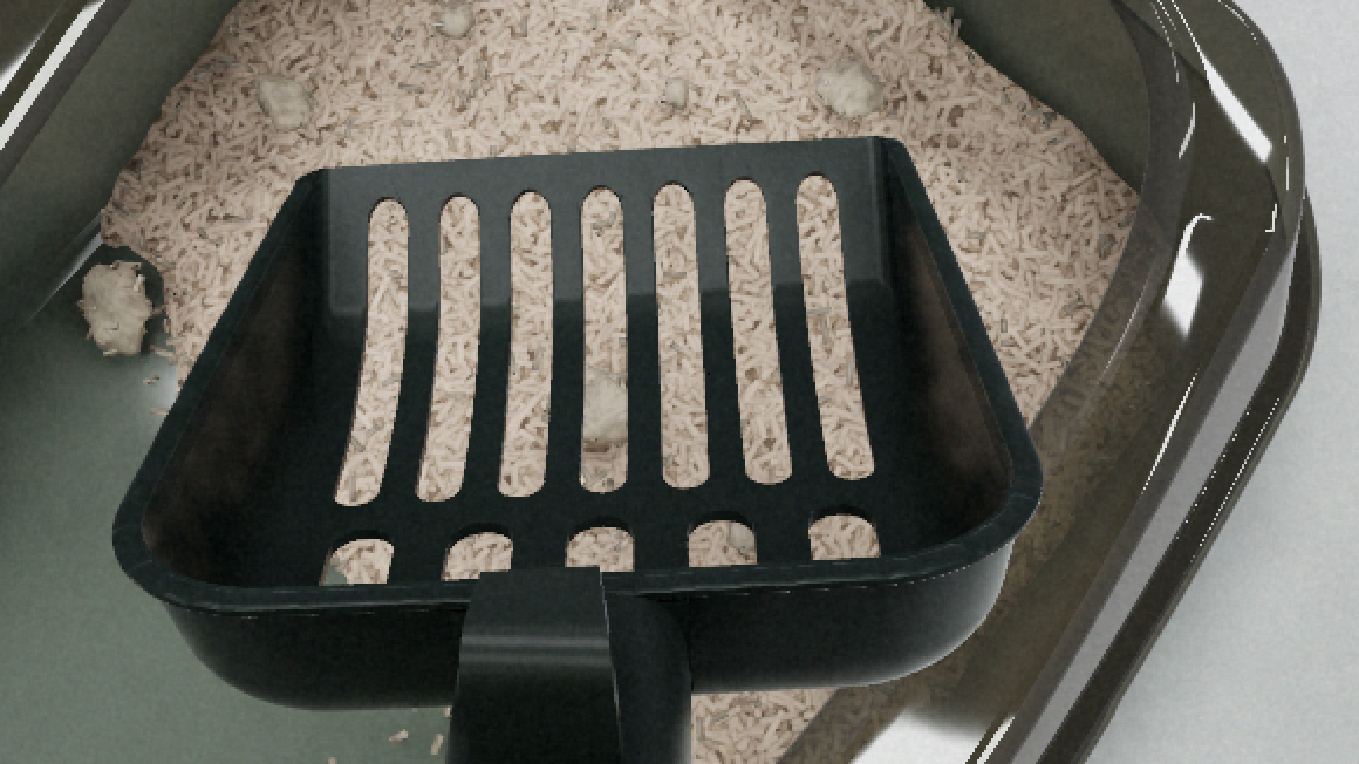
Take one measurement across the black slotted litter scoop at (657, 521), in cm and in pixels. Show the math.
Real span ≈ 9.2 cm
Edges: (318, 712), (988, 336)
Span in pixels = √((988 - 318)² + (712 - 336)²) = 768 px
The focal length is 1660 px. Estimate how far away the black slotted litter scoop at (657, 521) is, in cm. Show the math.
Distance from the camera = focal length · real span / span in pixels = 1660 · 9.2 / 768 = 19.9 cm
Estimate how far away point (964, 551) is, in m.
0.17
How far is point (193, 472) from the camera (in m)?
0.20
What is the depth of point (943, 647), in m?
0.19
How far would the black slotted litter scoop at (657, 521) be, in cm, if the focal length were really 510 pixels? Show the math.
Distance from the camera = focal length · real span / span in pixels = 510 · 9.2 / 768 = 6.1 cm
